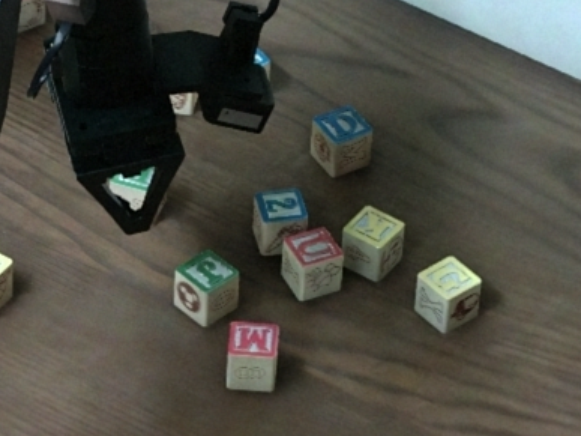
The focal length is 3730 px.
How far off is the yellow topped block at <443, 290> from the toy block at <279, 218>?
0.4 feet
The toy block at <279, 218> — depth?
7.9 feet
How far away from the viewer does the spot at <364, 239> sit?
7.9 feet
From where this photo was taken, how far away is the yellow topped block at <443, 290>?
7.8 feet
